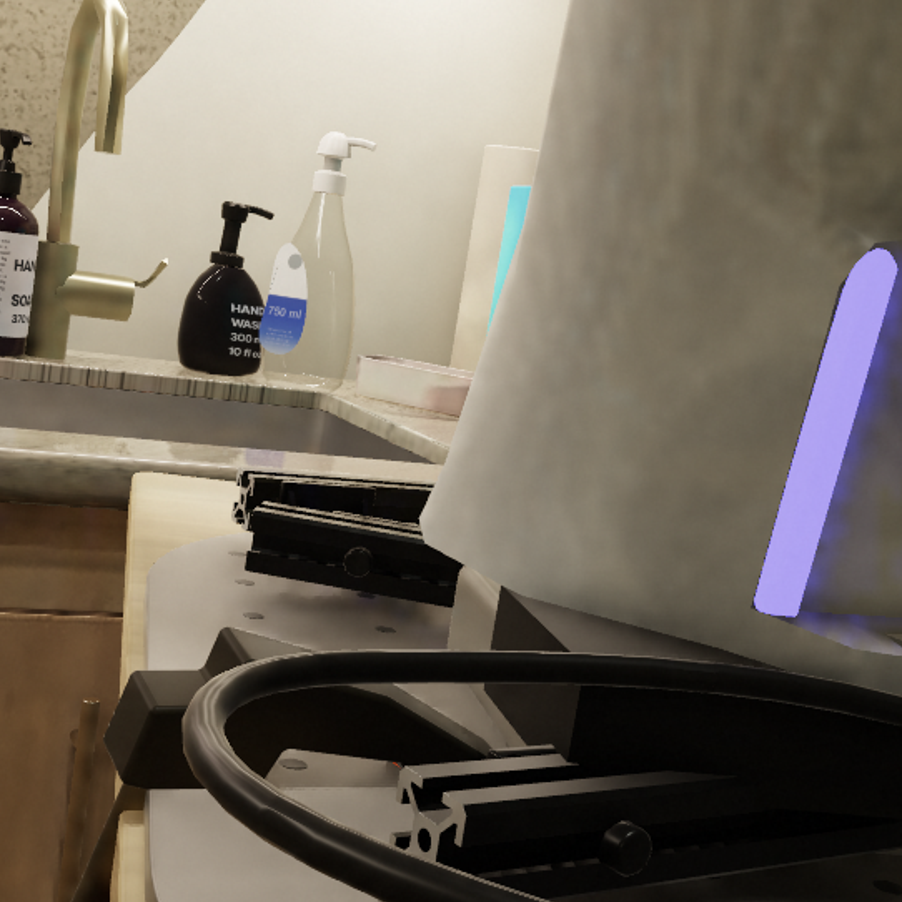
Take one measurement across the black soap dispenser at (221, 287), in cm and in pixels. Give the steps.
Real span: about 7.1 cm
Opposite edges: (191, 285), (259, 291)
Span in pixels = sqrt((259 - 191)^2 + (291 - 285)^2) = 68 px
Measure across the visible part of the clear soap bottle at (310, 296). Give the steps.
Real span: about 26.2 cm
Opposite edges: (299, 389), (331, 131)
Span in pixels = sqrt((331 - 299)^2 + (389 - 131)^2) = 260 px
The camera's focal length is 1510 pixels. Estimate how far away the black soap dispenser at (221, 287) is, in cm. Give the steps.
Depth = focal length * real span / span in pixels = 1510 * 7.1 / 68 = 157.7 cm
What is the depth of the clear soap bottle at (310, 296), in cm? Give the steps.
Depth = focal length * real span / span in pixels = 1510 * 26.2 / 260 = 152.2 cm
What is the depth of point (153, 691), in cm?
30.9
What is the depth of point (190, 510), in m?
0.636
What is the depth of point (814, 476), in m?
0.297
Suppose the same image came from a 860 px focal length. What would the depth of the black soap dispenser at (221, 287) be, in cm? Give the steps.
Depth = focal length * real span / span in pixels = 860 * 7.1 / 68 = 89.8 cm
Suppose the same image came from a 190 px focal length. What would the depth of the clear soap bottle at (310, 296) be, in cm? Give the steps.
Depth = focal length * real span / span in pixels = 190 * 26.2 / 260 = 19.1 cm
